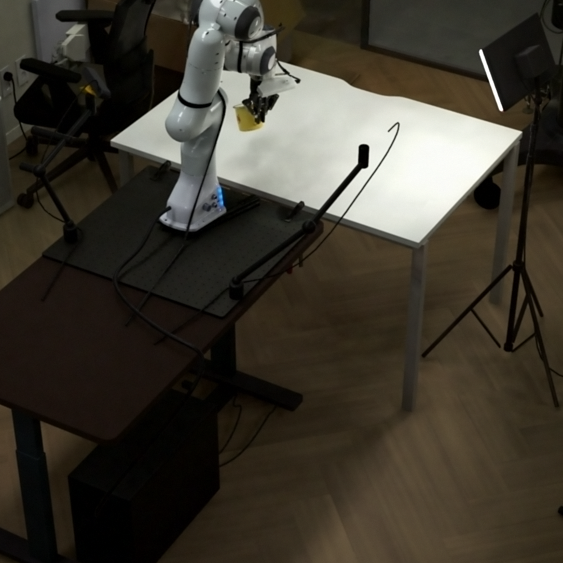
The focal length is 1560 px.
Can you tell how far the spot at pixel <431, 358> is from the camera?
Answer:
5.61 m.
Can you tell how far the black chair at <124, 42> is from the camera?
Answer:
5.93 m.
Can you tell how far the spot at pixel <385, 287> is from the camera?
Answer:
5.95 m.
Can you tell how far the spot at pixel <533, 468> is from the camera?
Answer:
5.14 m.
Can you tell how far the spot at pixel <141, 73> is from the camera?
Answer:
6.14 m.
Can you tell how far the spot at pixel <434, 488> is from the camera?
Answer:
5.07 m.
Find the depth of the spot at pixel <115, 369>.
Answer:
4.36 m.
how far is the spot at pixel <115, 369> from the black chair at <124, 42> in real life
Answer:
1.95 m.
